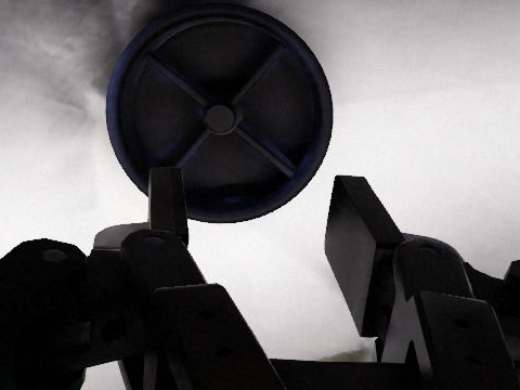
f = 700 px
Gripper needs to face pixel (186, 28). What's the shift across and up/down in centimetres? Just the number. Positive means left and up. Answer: 0.9, 2.6
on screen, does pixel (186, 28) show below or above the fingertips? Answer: above
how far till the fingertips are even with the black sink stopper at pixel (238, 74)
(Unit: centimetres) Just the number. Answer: 9.8
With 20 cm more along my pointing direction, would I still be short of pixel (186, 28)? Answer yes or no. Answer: no
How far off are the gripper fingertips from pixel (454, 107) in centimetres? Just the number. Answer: 14.8
